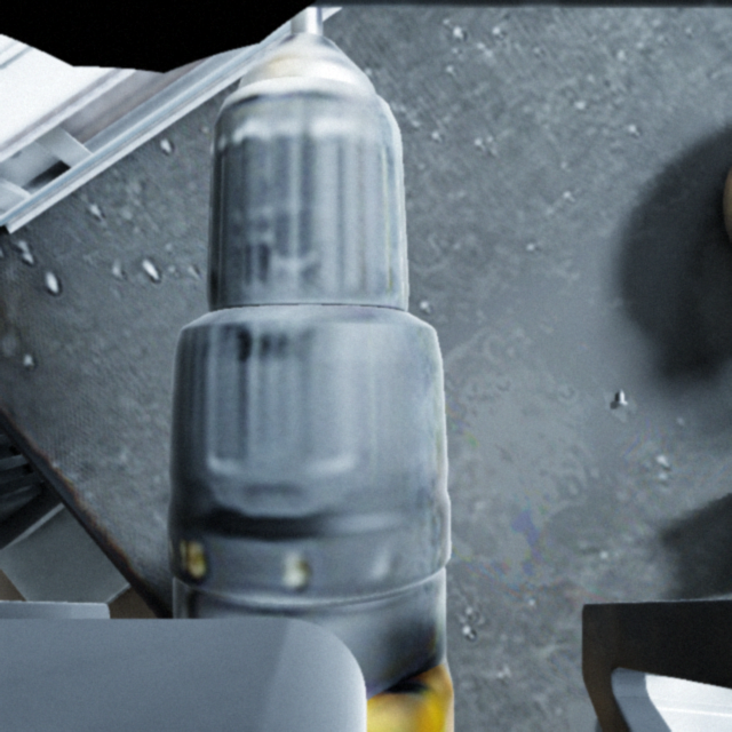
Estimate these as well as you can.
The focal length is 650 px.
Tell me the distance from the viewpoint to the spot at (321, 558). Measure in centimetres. around 9.6 cm
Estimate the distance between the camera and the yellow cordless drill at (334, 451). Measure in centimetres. around 9.7 cm
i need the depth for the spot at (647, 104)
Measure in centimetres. around 31.5 cm
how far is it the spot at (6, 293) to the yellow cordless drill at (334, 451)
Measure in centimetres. around 27.4 cm
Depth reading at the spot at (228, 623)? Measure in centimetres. around 4.8 cm
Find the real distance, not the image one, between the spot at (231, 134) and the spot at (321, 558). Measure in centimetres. around 7.0 cm
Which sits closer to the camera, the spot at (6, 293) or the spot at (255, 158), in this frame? the spot at (255, 158)
